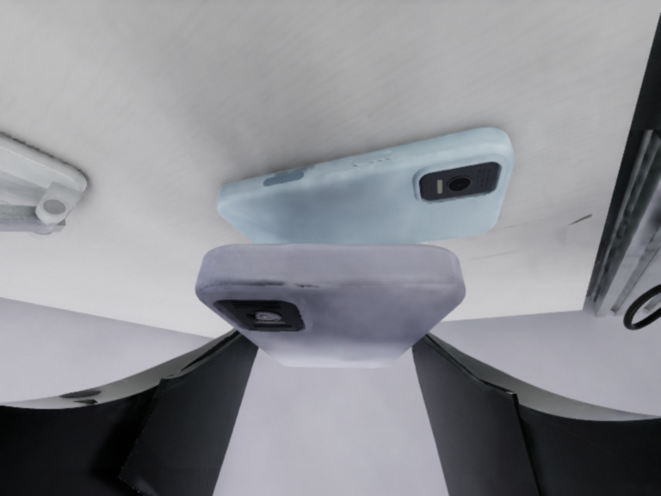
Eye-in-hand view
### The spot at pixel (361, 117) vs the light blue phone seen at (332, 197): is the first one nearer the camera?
Yes

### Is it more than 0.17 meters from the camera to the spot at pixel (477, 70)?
No

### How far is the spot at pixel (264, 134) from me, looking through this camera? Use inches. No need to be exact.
Roughly 5 inches

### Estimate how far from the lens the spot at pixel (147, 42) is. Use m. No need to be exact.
Roughly 0.09 meters

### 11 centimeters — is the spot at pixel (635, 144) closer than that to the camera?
No

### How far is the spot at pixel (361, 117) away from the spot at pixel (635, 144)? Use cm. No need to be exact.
Roughly 14 centimeters

